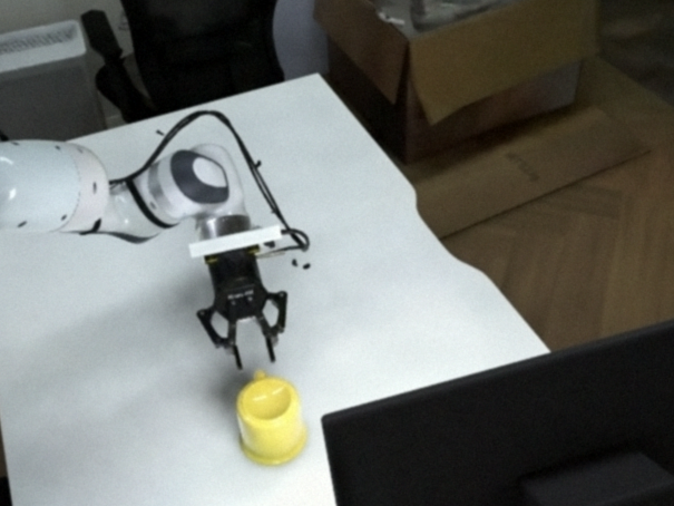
1. depth check: the black chair at (181,41) vs the open carton at (506,17), which is farther
the open carton
2. depth check: the spot at (264,41) vs the yellow cup at (266,419), which is farther
the spot at (264,41)
3. depth check: the spot at (28,376) vs the spot at (365,438), which is farther
the spot at (28,376)
4. depth check: the spot at (91,444) vs the spot at (319,293), which is farther
the spot at (319,293)
